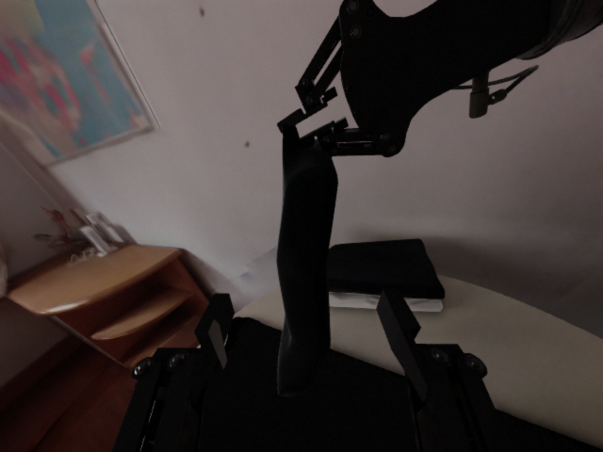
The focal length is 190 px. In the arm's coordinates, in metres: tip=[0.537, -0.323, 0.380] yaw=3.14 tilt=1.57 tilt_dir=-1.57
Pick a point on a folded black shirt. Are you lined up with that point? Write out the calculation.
Folded black shirt: pixel (302, 302)
Where the gripper would land if lowered straight down: (351, 450)
Gap right in the image ≈ -0.010 m
Gap up in the image ≈ 0.036 m
Image right, in the arm's axes = (cos(yaw), sin(yaw)) = (cos(3.14), sin(3.14)) = (-1.000, 0.002)
Image up, in the arm's axes = (-sin(yaw), cos(yaw)) = (-0.002, -1.000)
Move = gap right * image right + gap up * image up = -0.010 * (-1.000, 0.002) + 0.036 * (-0.002, -1.000) = (0.010, -0.036) m
Target = tip + move = (0.537, -0.323) + (0.010, -0.036) = (0.547, -0.359) m
Distance to move = sqrt(0.010^2 + (-0.036)^2) = 0.037 m
Lined up (within 0.02 m)? 0.037 >= 0.02, so no
